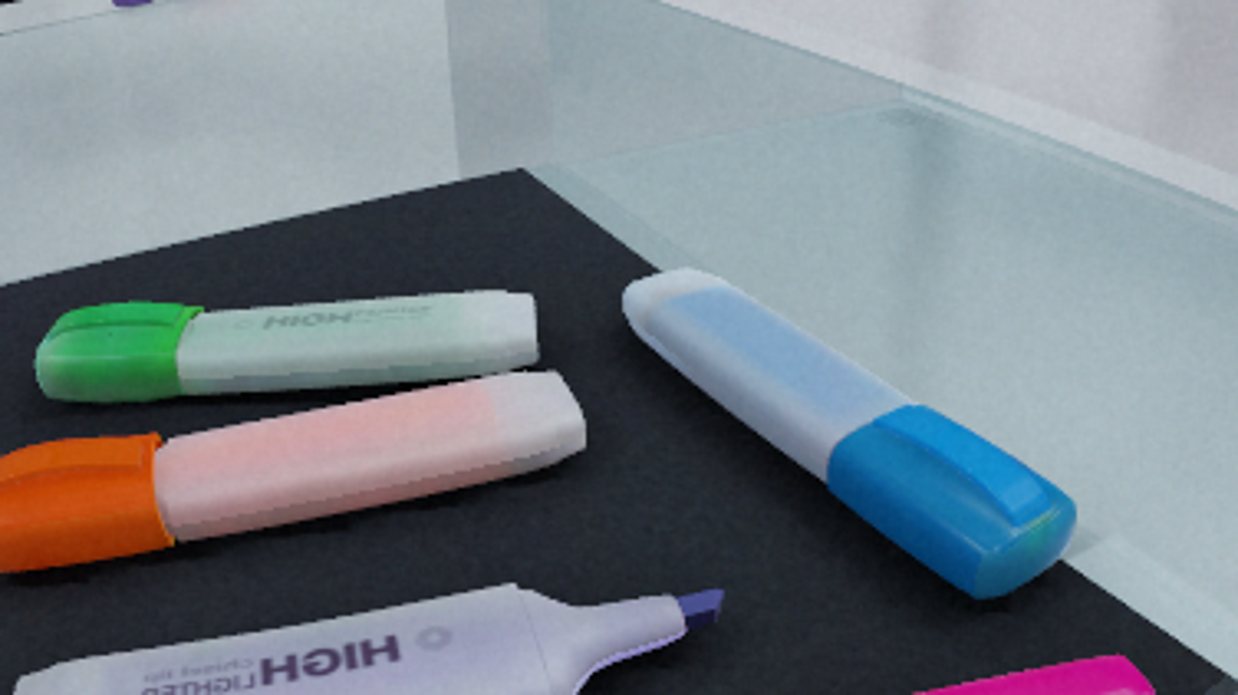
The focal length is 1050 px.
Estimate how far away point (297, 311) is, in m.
0.220
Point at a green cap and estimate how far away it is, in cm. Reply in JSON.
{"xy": [87, 340], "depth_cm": 20.0}
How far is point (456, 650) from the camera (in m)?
0.131
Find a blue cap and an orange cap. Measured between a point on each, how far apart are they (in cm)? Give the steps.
Blue cap: at (969, 489), depth: about 16.4 cm
Orange cap: at (21, 515), depth: about 14.6 cm
Offset in the image plane: about 16.2 cm
Depth offset = 16.4 - 14.6 = 1.8 cm
Distance = sqrt(offset in the image plane^2 + depth offset^2) = sqrt(16.2^2 + 1.8^2) = 16.3 cm
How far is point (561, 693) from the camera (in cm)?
13.1
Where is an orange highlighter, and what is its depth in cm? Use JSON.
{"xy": [297, 479], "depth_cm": 16.7}
